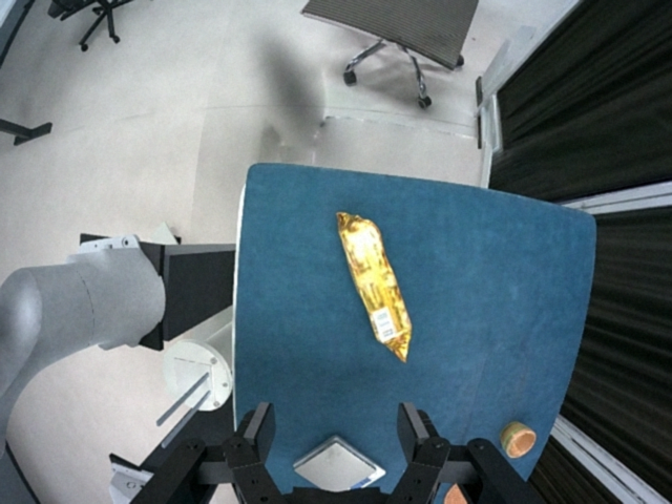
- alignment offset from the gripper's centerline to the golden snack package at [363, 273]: 3.1 cm right, 6.6 cm up
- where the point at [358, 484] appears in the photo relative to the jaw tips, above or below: below
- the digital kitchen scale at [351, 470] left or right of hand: right
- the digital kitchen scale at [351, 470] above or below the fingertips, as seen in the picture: below
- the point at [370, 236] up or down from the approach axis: up
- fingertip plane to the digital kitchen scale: 22.7 cm
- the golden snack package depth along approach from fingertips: 18.2 cm
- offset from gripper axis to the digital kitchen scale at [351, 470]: 2.4 cm right, 26.5 cm down
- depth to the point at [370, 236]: 32.4 cm
